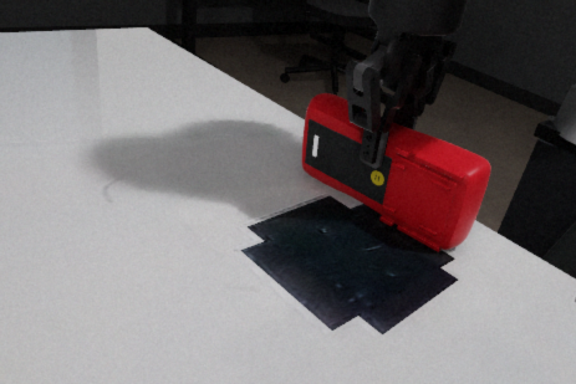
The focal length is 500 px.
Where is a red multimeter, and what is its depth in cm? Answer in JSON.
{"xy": [443, 200], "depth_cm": 42.1}
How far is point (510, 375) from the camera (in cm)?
33.9
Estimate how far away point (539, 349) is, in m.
0.36
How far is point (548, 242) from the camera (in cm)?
100.6
